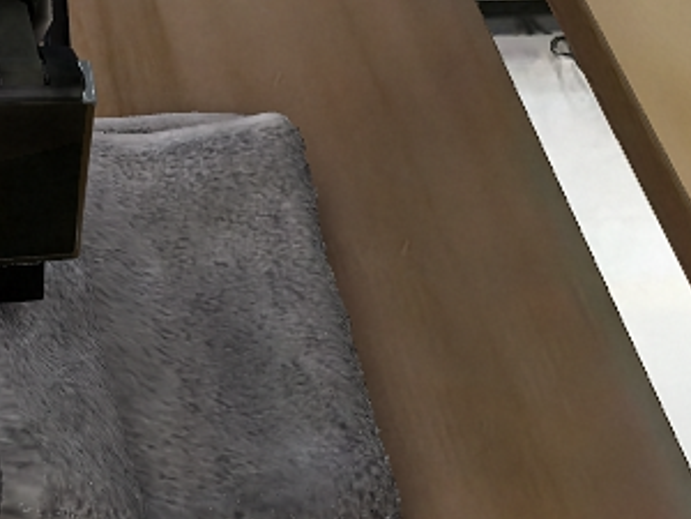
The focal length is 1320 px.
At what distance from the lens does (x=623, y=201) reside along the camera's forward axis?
1578mm

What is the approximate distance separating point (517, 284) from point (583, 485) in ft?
0.286

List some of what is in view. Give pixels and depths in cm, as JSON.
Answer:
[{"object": "gray cloth", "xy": [143, 370], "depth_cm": 41.5}]

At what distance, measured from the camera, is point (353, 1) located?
0.581 meters

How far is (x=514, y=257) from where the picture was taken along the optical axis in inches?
19.58

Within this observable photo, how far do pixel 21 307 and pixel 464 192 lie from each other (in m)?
0.188

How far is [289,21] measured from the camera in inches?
22.20

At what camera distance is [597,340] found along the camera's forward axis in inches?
18.78

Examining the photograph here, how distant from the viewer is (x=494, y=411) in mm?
448

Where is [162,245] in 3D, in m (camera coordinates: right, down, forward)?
(-0.061, -0.004, 0.457)

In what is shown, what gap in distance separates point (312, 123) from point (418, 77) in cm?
5.7

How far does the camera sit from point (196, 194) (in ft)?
1.541

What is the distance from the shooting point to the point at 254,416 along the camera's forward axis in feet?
1.352

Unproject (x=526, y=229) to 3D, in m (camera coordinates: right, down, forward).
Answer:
(0.070, -0.012, 0.508)

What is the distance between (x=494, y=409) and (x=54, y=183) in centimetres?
18.8
